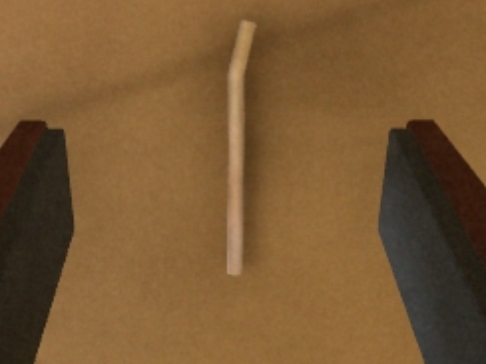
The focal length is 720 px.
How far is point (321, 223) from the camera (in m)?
0.157
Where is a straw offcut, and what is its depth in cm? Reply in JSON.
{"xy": [243, 46], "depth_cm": 14.4}
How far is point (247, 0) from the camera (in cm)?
14.5
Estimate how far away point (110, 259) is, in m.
0.160
